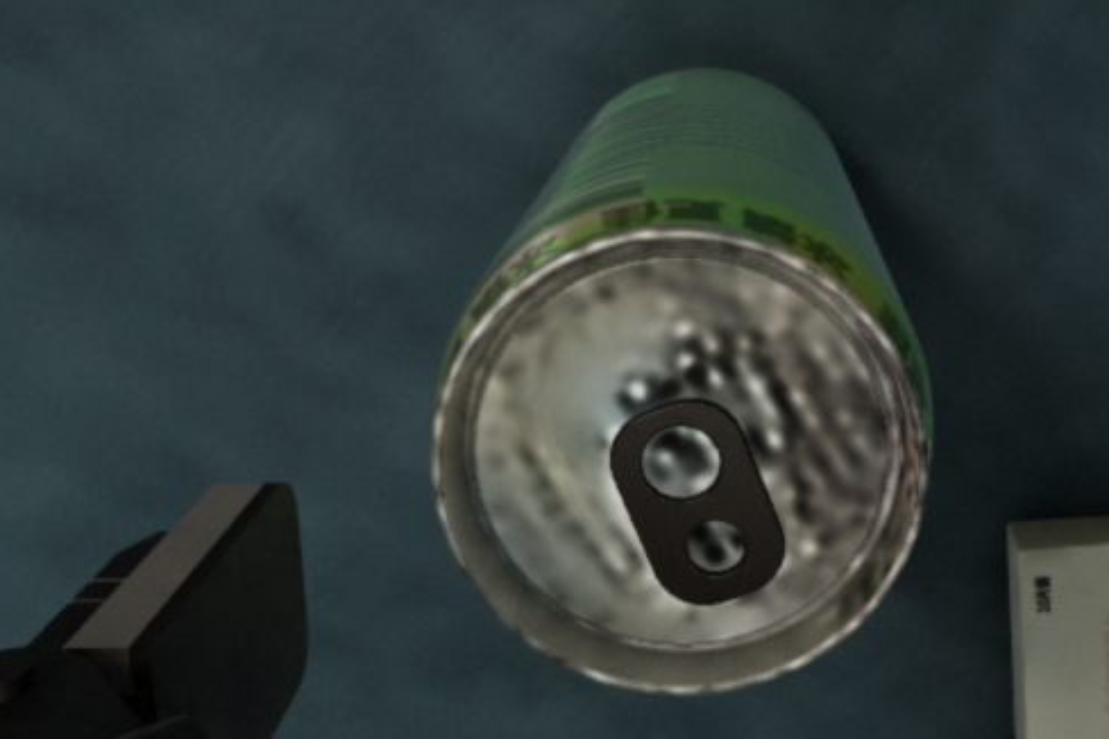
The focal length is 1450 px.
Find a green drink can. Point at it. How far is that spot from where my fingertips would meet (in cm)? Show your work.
Where the fingertips would meet: pixel (722, 543), depth ≈ 15.2 cm
Green drink can: pixel (697, 295), depth ≈ 15.6 cm
Ahead = object depth - fingertip depth = 15.6 - 15.2 = 0.4 cm
Right of the fingertips ≈ -0.3 cm
Down from the fingertips ≈ -2.6 cm
Distance = √(ahead² + right² + down²) = √(0.4² + (-0.3)² + (-2.6)²) = 2.6 cm
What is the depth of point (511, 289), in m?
0.15
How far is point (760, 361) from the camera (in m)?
0.16
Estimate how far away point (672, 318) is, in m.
0.16
